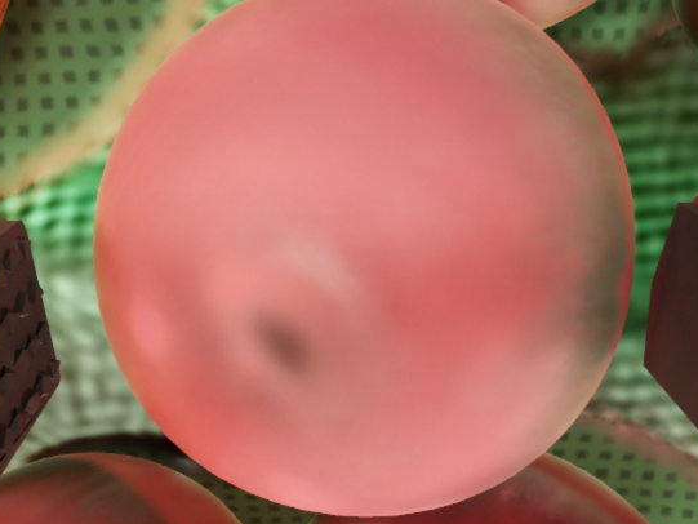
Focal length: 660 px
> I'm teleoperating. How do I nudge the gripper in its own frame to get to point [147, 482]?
Left by 4.0 centimeters, down by 5.5 centimeters and forward by 2.5 centimeters
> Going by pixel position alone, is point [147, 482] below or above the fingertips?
Below
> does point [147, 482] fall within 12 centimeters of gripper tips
Yes
